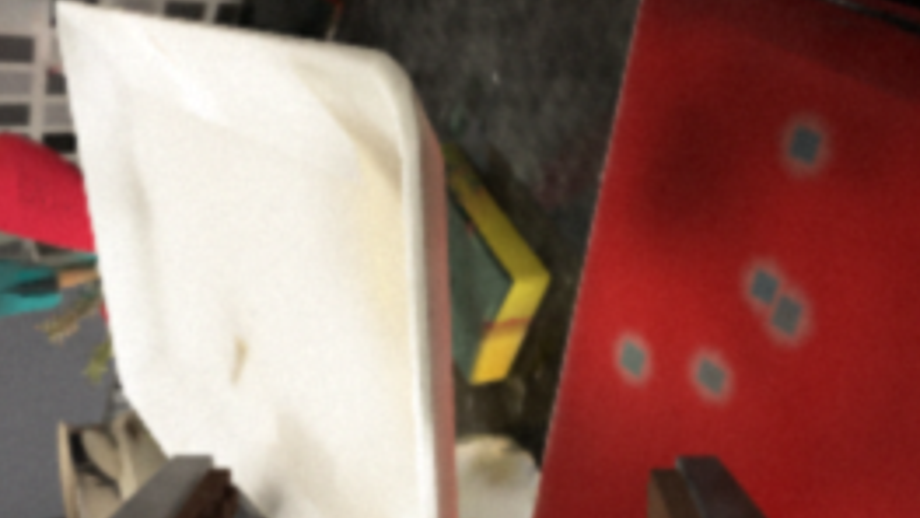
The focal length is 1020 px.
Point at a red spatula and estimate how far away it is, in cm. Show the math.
Pixel: (12, 162)
Endpoints: (25, 237), (47, 147)
Span in the image = √((47 - 25)² + (237 - 147)²) = 93 px
True span ≈ 5.5 cm
Depth = focal length × true span / span in the image = 1020 × 5.5 / 93 = 60.3 cm
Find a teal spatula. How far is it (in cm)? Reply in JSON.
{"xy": [15, 295], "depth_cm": 65.2}
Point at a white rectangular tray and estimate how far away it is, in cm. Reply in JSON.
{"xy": [316, 418], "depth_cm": 21.9}
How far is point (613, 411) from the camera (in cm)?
32.2
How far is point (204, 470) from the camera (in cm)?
10.7
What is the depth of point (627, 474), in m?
0.323
